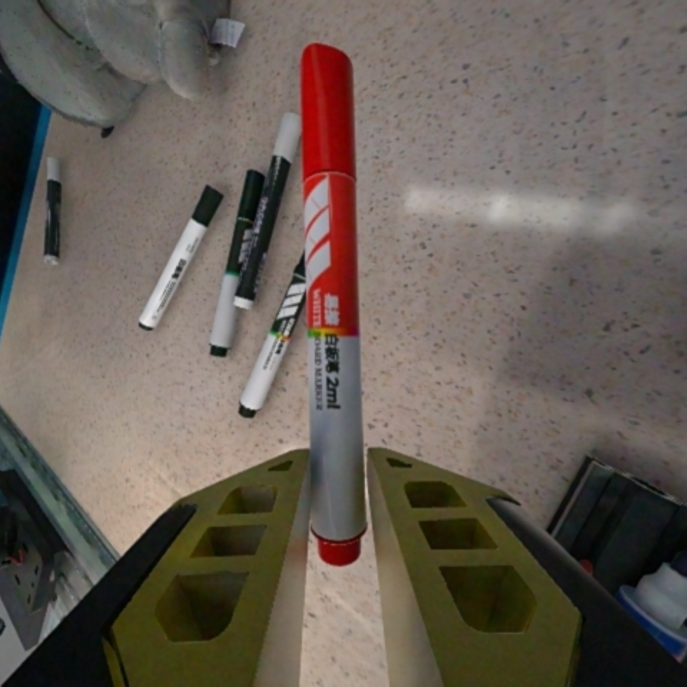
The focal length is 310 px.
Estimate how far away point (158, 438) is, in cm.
28.5
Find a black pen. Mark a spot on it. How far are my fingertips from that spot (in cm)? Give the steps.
Where the fingertips would meet: pixel (338, 463), depth ≈ 9.5 cm
Black pen: pixel (251, 271), depth ≈ 22.7 cm
Forward = object depth - fingertip depth = 22.7 - 9.5 = 13.2 cm
Right of the fingertips ≈ -6.4 cm
Down from the fingertips ≈ -9.0 cm
Total distance = √(forward² + right² + down²) = √(13.2² + (-6.4)² + (-9.0)²) = 17.2 cm
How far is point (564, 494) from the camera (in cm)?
13.9
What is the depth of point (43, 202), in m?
0.45
